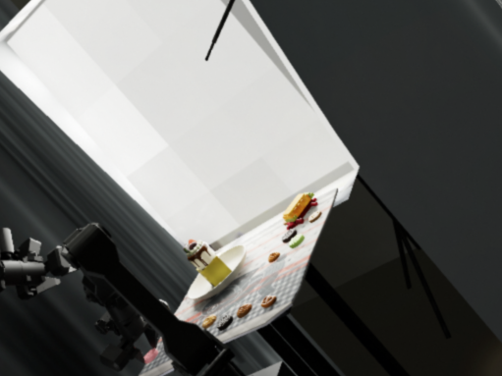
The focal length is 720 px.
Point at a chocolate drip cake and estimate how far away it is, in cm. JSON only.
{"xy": [197, 252], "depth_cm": 180.0}
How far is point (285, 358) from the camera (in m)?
2.027
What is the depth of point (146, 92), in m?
2.022
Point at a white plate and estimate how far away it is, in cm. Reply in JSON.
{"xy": [201, 289], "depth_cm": 188.1}
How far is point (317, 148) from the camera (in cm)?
191.3
